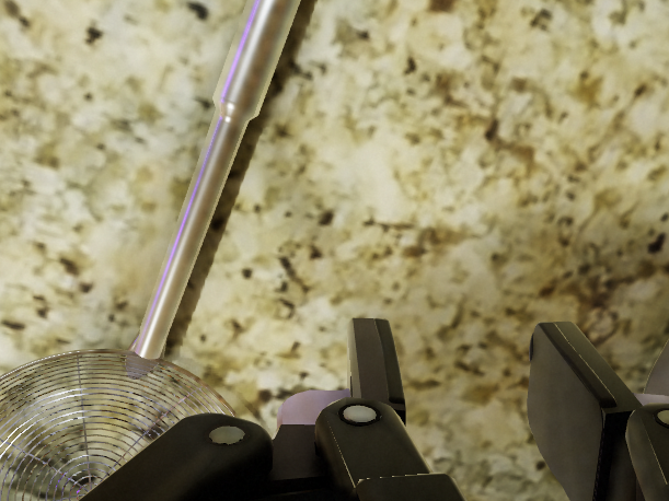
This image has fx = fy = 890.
> what depth is the metal utensil at 269,28 at
In cm, please.
approximately 30.7cm
> What's the spatial distance between the metal utensil at 269,28 and the point at 298,438? In cm, please.
approximately 20.9cm
> Give the depth of the point at 61,416 relative to the camera. In cm, please.
approximately 37.0cm
